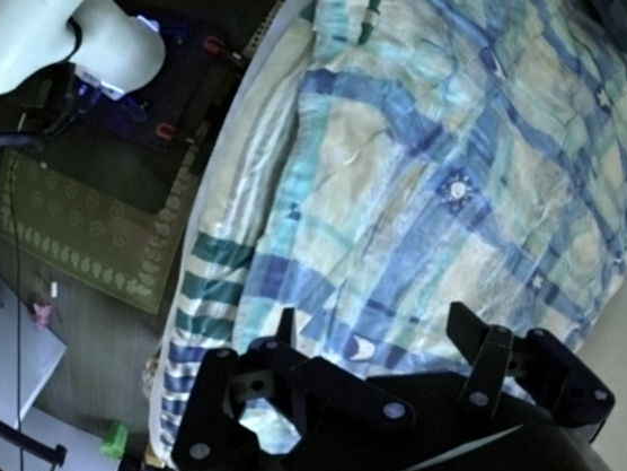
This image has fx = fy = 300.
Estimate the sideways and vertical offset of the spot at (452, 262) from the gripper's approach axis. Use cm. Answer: 22.4 cm to the right / 6.5 cm down
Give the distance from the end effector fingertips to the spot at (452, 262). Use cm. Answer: 41.1 cm
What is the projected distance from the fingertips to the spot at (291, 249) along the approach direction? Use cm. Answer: 27.7 cm
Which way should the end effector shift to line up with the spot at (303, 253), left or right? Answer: left
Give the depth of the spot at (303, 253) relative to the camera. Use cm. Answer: 44.8 cm
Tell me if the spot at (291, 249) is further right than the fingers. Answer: no
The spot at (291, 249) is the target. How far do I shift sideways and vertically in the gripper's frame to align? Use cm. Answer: 6.8 cm to the left / 2.8 cm down
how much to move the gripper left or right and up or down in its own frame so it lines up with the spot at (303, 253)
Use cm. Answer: 4.9 cm to the left / 3.5 cm down
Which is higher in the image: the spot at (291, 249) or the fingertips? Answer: the spot at (291, 249)
